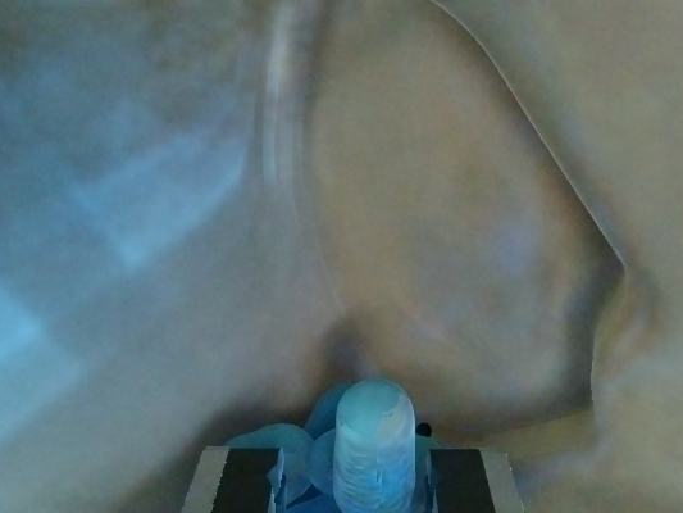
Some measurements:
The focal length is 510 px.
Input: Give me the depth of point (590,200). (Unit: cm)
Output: 6.6 cm
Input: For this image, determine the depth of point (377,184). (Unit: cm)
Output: 10.6 cm
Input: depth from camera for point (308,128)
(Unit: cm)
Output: 10.6 cm
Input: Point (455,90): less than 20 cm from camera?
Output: yes
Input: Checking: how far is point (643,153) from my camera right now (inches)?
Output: 2.3 in
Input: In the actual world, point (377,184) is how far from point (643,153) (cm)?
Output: 5.6 cm
